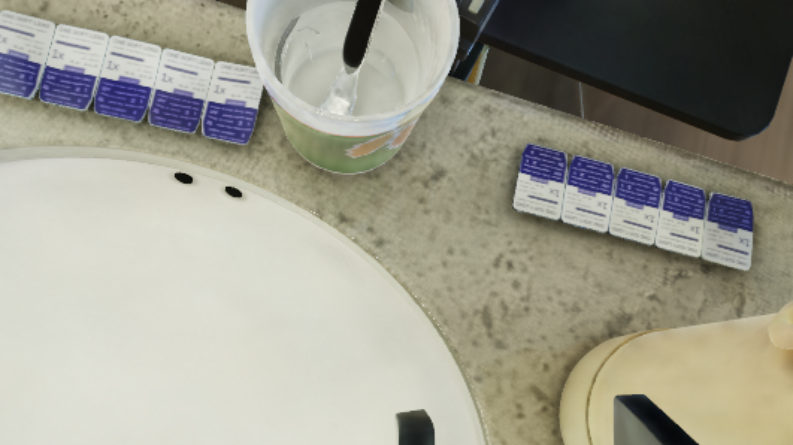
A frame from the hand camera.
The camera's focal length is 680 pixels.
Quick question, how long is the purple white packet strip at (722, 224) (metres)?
0.147

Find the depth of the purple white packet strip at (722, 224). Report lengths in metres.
0.409

